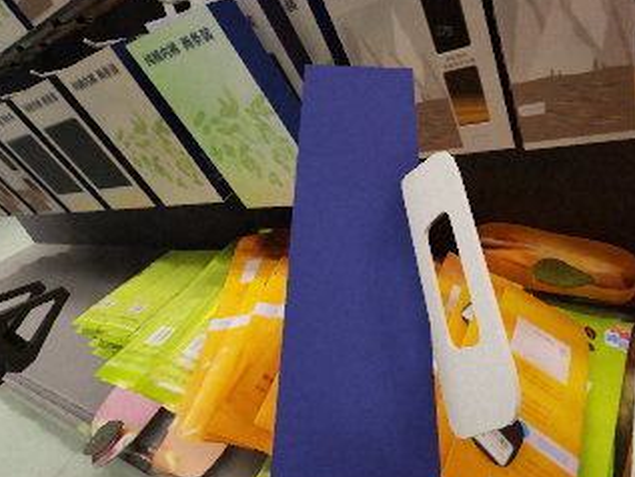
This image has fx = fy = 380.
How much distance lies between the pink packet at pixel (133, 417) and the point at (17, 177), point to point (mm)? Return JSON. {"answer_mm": 478}
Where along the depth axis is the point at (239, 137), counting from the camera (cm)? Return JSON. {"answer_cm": 38}
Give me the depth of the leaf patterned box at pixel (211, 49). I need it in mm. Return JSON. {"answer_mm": 318}
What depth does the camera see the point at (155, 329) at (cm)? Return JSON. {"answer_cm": 60}
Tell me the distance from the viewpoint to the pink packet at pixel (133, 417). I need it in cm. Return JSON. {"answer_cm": 65}
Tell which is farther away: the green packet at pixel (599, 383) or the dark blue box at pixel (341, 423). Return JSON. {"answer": "green packet"}
